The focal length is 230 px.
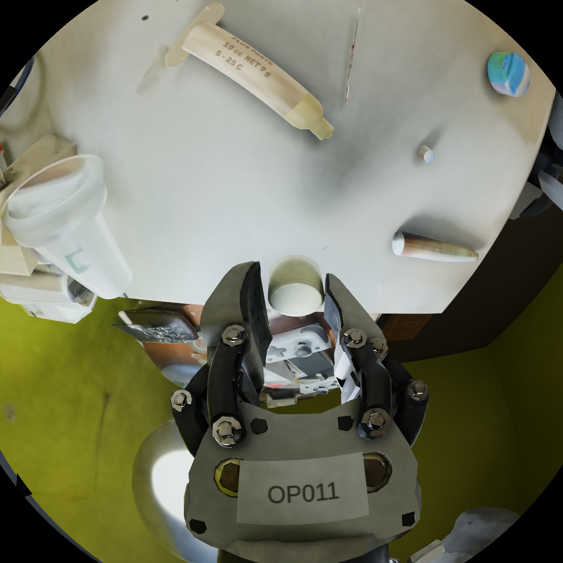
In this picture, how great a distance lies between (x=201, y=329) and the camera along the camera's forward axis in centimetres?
8.5

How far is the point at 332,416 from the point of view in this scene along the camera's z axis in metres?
0.061

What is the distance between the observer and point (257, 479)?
48 mm

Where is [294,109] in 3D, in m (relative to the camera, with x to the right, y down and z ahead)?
(0.006, -0.076, 0.083)

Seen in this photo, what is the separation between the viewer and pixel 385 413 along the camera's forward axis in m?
0.055

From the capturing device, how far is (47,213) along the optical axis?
49 millimetres

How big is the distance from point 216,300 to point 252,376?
0.121 feet

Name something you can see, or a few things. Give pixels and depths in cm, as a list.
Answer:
- tapered tube [441, 250]: 14.4 cm
- bottle cap [302, 286]: 11.4 cm
- dark shiny pouch [166, 330]: 23.2 cm
- beige flux syringe [201, 44]: 5.7 cm
- white tapered cylinder [77, 237]: 6.8 cm

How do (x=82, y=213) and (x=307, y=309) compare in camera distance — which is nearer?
(x=82, y=213)

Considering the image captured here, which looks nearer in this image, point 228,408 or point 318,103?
point 228,408

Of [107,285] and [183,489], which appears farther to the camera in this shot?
[183,489]

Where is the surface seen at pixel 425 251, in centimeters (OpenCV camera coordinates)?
(10.4, -2.1, 14.4)

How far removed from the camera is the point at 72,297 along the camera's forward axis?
0.357ft

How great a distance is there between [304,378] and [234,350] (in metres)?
0.314

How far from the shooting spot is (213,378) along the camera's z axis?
0.216 feet

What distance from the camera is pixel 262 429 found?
0.060m

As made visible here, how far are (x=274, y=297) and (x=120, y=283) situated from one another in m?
0.092

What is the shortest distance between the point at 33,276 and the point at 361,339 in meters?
0.194
